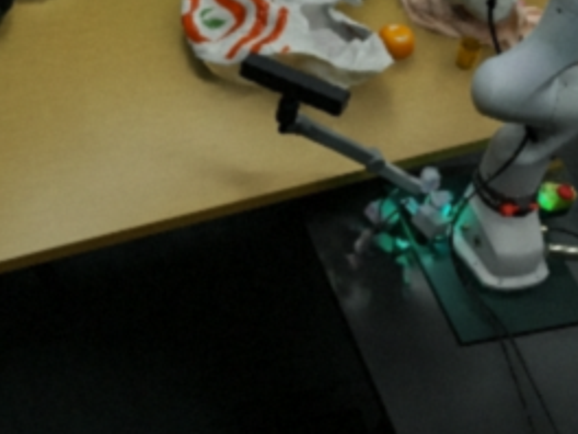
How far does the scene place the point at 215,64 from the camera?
2192 millimetres

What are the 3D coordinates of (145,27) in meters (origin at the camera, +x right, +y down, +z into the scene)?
(-0.278, -0.367, 2.307)

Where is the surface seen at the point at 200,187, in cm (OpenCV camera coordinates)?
(-15.4, -5.1, 205.4)

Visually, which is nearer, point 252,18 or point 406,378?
point 406,378

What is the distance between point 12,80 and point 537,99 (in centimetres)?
93.0

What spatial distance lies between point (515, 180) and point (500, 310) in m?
0.240

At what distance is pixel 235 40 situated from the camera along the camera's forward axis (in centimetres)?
220.2

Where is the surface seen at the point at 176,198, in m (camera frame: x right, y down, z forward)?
(-0.193, -0.032, 2.027)

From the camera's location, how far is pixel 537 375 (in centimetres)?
208.0

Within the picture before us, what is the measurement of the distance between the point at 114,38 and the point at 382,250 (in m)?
0.650

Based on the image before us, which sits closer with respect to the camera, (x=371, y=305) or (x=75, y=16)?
(x=371, y=305)

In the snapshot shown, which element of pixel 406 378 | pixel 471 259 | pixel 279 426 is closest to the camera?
pixel 406 378

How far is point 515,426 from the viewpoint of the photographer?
200.0cm

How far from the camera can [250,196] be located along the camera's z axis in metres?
2.062

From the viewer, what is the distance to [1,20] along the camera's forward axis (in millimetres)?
2203

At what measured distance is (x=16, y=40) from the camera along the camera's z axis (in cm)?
221.6

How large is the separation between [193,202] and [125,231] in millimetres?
134

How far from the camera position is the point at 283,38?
2.187 metres

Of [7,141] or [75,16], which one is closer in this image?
[7,141]

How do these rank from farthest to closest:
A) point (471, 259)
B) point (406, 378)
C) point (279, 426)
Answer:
1. point (279, 426)
2. point (471, 259)
3. point (406, 378)

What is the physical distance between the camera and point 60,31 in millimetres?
2254

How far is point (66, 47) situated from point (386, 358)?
833 millimetres

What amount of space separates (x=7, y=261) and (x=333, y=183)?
0.606 m
